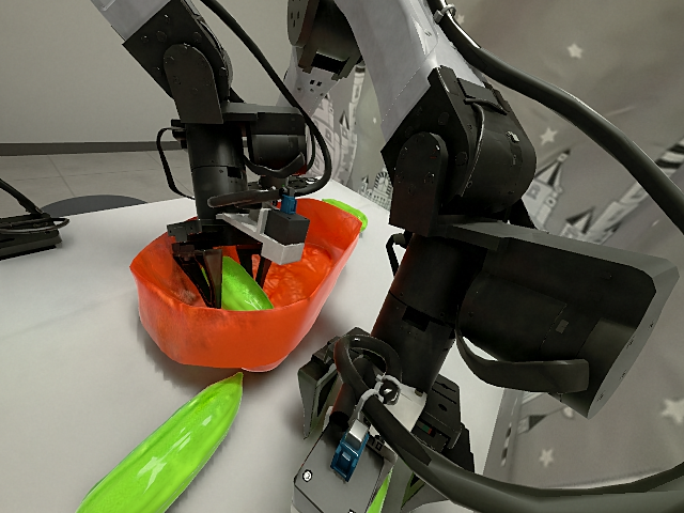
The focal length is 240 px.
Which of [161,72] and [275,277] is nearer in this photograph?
[161,72]

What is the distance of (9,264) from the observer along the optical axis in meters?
0.29

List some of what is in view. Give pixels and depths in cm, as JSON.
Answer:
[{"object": "green vegetable", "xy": [182, 450], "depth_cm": 16.9}]

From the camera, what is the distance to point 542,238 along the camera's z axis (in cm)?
12.0

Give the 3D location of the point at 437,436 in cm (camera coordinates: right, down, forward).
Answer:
(6.0, 11.2, 15.1)

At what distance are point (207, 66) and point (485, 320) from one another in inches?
10.78

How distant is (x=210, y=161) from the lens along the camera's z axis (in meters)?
0.25

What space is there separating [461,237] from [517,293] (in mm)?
38

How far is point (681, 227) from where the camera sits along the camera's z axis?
127mm

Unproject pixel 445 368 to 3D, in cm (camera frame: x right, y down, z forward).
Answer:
(13.8, 14.9, 32.4)

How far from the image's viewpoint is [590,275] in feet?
0.31

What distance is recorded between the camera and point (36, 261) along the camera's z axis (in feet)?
0.99

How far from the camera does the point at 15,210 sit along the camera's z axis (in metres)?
1.31

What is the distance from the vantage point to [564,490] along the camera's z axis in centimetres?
7.9

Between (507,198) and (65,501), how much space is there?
1.176 feet

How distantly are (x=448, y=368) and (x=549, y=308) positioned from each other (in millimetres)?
260

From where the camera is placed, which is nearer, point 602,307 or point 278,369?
point 602,307

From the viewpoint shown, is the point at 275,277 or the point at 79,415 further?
the point at 275,277
